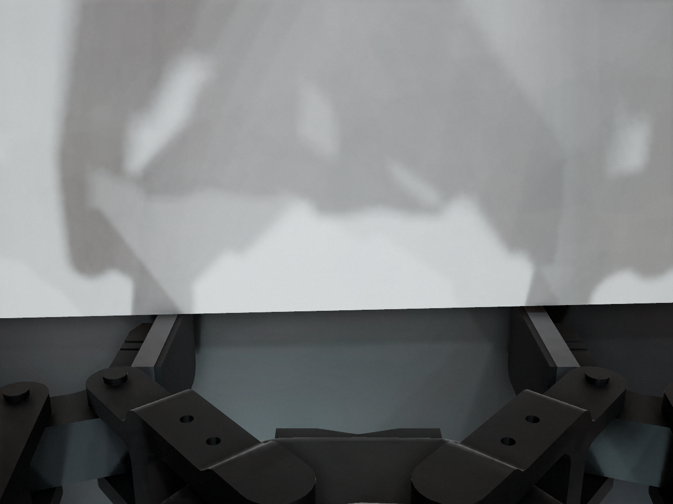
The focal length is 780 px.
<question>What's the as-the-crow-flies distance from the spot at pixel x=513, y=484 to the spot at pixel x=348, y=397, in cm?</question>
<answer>10</answer>
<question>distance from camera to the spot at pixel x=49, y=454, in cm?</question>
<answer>16</answer>
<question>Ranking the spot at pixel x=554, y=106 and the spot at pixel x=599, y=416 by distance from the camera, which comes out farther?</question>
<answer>spot at pixel x=554, y=106</answer>
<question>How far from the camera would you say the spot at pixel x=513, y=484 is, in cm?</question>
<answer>12</answer>
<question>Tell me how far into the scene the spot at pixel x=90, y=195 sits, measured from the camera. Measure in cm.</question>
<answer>18</answer>
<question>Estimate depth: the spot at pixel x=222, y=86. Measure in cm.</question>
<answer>18</answer>
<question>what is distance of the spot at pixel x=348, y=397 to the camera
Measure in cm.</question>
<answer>22</answer>
